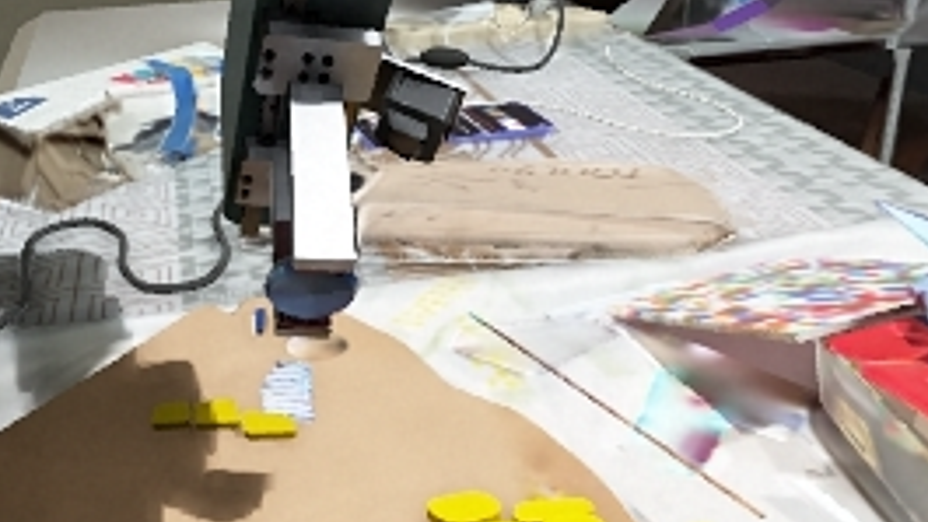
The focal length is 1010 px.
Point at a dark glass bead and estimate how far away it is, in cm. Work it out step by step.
Pixel: (323, 289)
Edge pixels: (266, 281), (353, 300)
Size in the image = sqrt((353 - 266)^2 + (300 - 281)^2) = 89 px
Actual size: about 2.8 cm
Depth = focal length * actual size / size in the image = 1010 * 2.8 / 89 = 31.8 cm
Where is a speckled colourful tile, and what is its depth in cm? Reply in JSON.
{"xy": [772, 306], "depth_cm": 50.1}
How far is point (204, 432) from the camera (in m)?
0.472
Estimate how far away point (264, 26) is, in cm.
31.0
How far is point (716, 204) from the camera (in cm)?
68.6
